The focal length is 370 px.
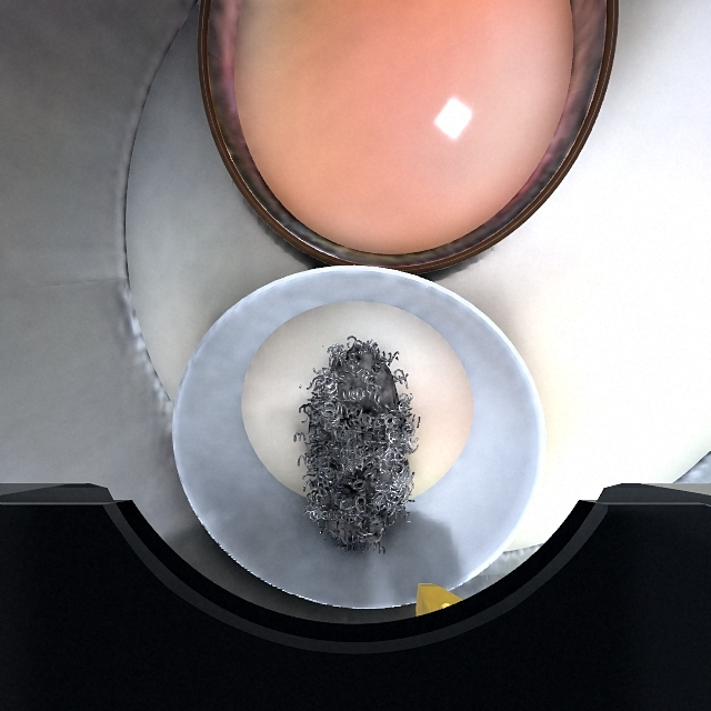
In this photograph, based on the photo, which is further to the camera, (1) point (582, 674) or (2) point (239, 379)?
(2) point (239, 379)

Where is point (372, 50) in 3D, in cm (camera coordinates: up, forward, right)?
(10.0, 12.3, 0.6)

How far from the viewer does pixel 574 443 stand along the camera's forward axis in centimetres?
17.0

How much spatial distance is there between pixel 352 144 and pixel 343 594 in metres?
0.18

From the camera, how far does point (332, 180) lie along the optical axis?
0.14 metres

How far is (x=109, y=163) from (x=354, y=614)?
0.685ft

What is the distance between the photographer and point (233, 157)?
0.13 metres

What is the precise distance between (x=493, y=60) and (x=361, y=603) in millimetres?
206

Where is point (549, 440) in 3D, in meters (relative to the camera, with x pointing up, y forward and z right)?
(-0.039, 0.170, 0.088)

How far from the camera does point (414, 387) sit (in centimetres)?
16.5

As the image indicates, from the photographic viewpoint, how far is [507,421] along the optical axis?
15.0cm

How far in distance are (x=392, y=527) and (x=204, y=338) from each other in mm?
123

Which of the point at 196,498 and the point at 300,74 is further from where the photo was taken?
the point at 196,498

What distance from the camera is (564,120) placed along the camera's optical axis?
0.397 ft

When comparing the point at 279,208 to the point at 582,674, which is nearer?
the point at 582,674

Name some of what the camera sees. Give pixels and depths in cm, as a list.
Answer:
- grey steel wool scrubber (360,491): 15.8 cm
- pale blue-grey bowl (513,447): 14.8 cm

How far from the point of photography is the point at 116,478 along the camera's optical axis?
142 mm

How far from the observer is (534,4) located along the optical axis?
11.5cm
